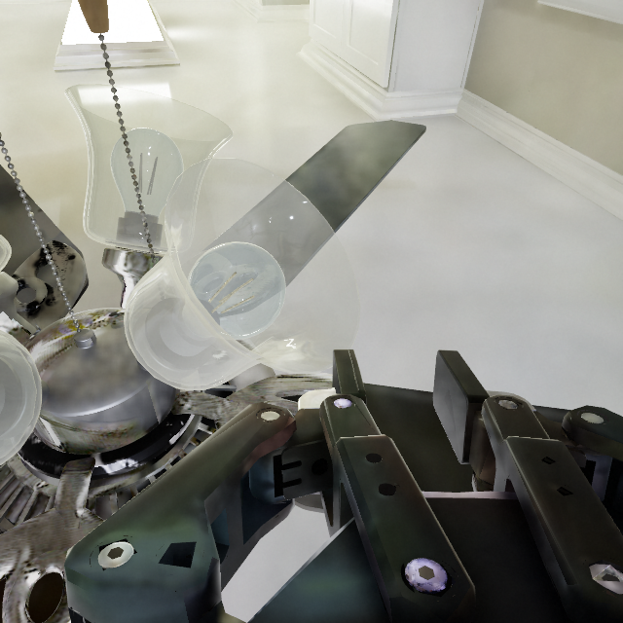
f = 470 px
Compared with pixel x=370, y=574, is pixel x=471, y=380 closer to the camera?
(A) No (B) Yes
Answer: (A) No
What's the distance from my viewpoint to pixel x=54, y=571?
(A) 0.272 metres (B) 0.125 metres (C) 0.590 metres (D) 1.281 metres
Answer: (A) 0.272 metres
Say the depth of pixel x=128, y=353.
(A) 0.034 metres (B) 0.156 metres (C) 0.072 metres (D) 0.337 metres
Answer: (D) 0.337 metres
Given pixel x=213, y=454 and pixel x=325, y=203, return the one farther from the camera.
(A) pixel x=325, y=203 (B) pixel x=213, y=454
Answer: (A) pixel x=325, y=203
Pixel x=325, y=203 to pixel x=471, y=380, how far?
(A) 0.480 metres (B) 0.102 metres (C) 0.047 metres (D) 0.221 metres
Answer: (A) 0.480 metres
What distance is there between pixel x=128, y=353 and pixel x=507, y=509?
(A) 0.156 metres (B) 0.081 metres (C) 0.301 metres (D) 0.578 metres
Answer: (C) 0.301 metres
